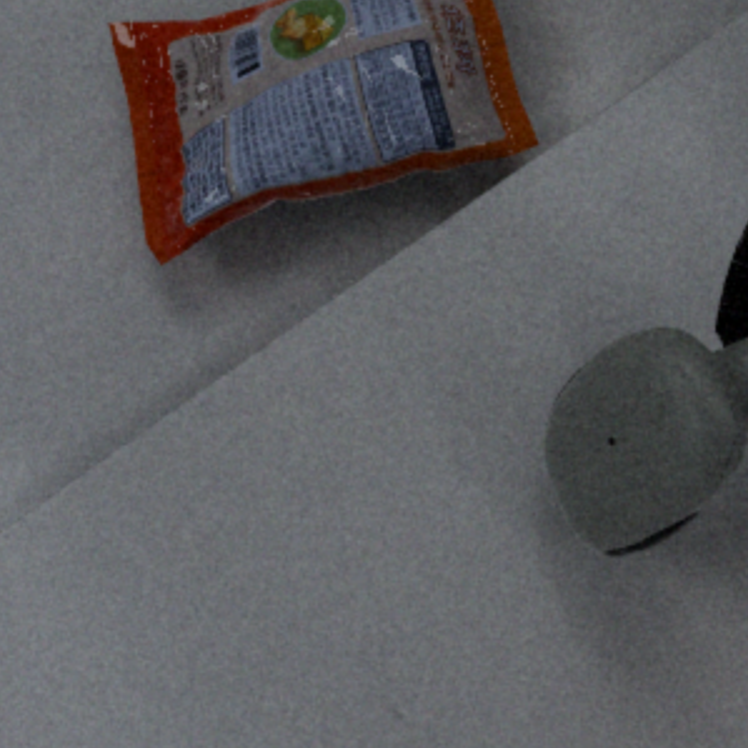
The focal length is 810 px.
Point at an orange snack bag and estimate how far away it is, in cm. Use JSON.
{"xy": [296, 83], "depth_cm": 42.1}
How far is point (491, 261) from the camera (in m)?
0.400
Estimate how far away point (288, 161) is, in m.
0.414
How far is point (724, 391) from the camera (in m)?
0.246
